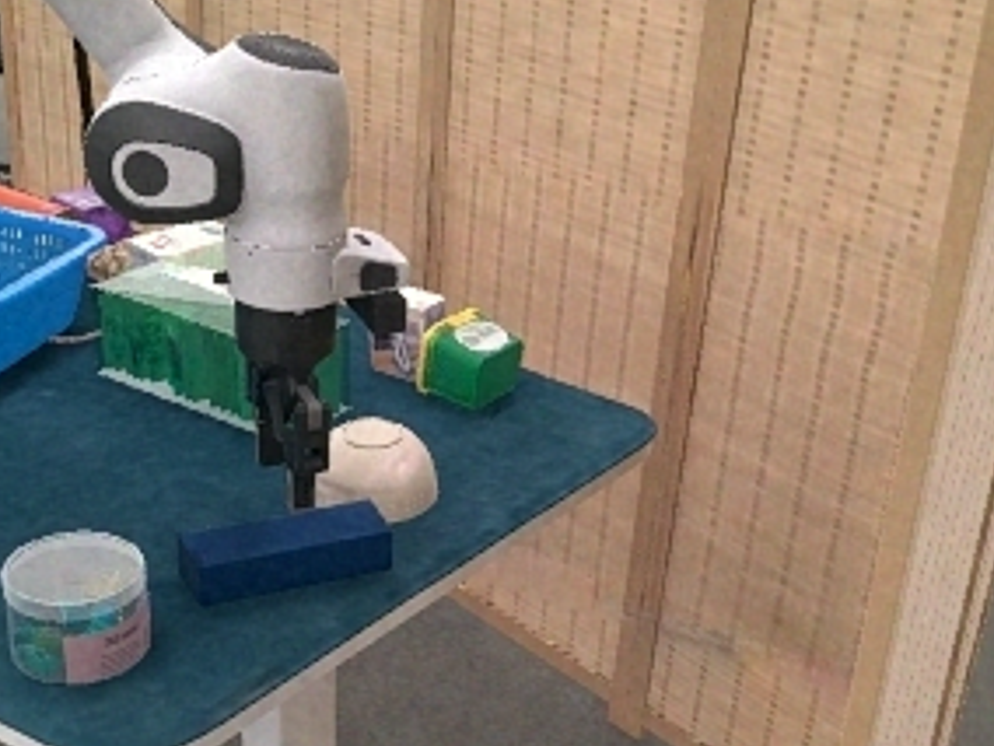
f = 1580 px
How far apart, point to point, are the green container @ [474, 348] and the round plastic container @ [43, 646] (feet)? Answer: roughly 1.8 ft
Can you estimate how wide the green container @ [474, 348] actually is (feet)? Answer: roughly 0.3 ft
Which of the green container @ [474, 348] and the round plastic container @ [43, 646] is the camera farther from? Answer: the green container
